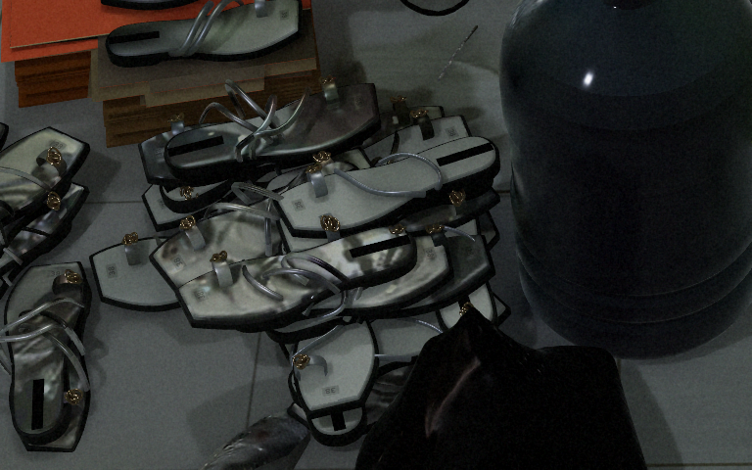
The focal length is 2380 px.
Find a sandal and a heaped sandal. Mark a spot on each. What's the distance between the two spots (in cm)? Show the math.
Sandal: pixel (220, 148), depth ≈ 272.2 cm
Heaped sandal: pixel (346, 376), depth ≈ 250.8 cm
Offset in the image plane ≈ 28.7 cm
Depth offset = 272.2 - 250.8 = 21.4 cm
Total distance = sqrt(offset in the image plane^2 + depth offset^2) = sqrt(28.7^2 + 21.4^2) = 35.8 cm
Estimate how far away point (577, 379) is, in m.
2.43
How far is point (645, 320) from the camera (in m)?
2.50
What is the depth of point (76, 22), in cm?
290.7
